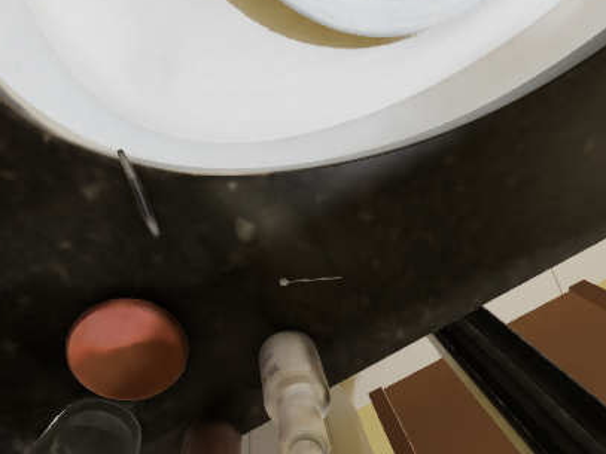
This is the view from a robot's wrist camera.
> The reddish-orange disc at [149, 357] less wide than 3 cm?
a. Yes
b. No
b
